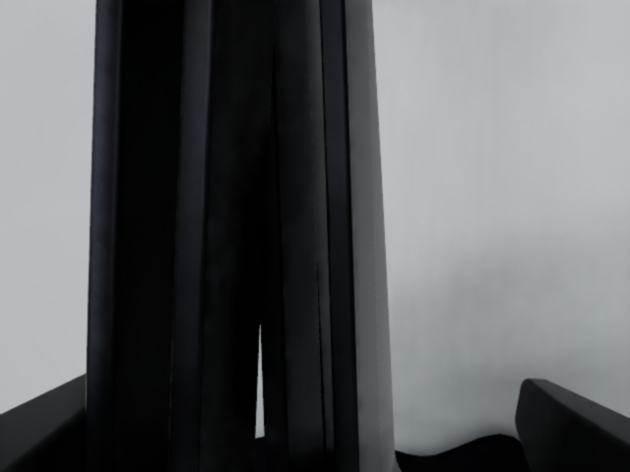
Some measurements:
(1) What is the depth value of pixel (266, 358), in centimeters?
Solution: 10.3 cm
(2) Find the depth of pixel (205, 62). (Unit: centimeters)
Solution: 7.5 cm
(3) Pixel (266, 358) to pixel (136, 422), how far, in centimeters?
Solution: 2.5 cm
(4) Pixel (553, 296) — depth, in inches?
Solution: 11.7 in
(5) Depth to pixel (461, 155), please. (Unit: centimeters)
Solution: 30.3 cm
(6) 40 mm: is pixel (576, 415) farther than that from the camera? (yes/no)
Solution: Yes
